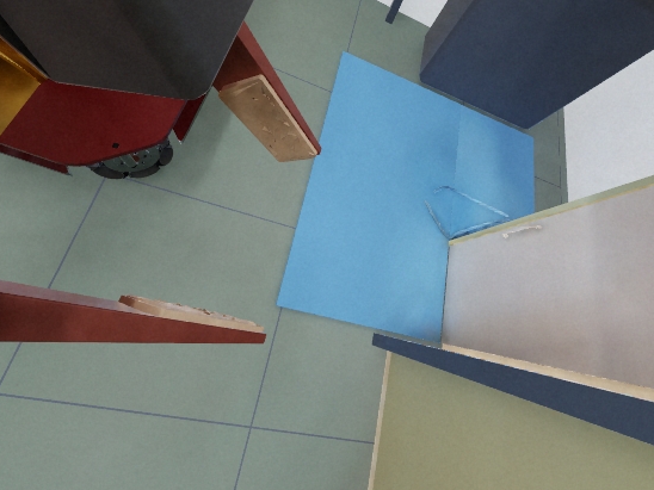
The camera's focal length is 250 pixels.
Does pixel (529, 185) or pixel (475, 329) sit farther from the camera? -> pixel (529, 185)
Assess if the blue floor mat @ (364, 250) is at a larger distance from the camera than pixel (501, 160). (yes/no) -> no
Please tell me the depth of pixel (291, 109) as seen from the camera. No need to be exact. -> 10 centimetres
